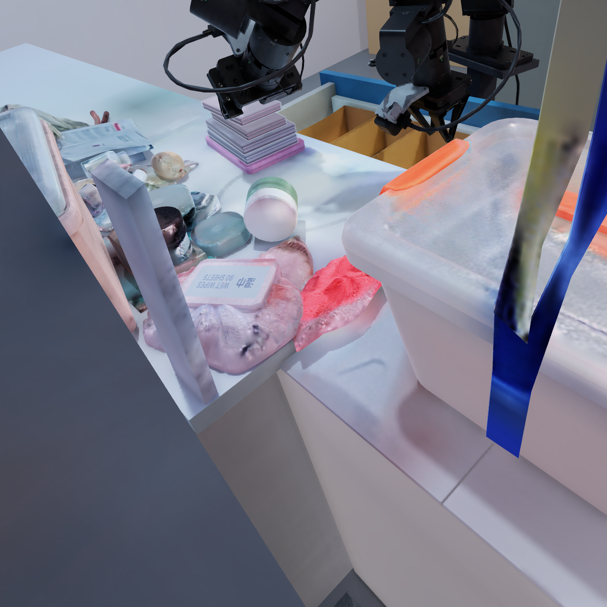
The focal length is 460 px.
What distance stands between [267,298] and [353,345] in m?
0.099

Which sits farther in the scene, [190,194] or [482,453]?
[190,194]

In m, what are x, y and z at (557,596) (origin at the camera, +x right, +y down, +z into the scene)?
(0.160, 0.184, 0.290)

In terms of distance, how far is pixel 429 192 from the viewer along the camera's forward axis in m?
0.342

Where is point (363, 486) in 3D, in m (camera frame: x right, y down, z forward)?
(0.064, 0.195, 0.492)

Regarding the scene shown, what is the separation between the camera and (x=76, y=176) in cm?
82.4

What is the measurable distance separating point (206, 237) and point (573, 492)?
0.456 m

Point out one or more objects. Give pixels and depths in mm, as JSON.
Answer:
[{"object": "false eyelash pack", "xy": [219, 131], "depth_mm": 754}, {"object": "clear storage box", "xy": [450, 361], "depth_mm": 336}, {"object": "rounded grey compact", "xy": [221, 228], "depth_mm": 587}, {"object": "flat rectangular pack", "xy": [282, 145], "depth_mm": 729}, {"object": "tall lavender slab", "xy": [121, 189], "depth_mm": 292}]

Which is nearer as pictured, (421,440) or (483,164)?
(483,164)

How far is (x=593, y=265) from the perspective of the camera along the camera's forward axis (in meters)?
0.262

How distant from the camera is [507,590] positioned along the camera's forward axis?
345mm

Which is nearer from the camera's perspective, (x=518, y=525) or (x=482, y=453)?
(x=518, y=525)

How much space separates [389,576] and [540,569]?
18.34 inches

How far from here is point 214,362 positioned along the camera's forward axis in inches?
17.42

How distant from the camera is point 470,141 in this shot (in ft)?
1.233

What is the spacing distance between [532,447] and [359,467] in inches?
7.00

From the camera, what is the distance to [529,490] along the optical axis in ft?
1.109

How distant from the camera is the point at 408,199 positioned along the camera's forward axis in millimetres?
338
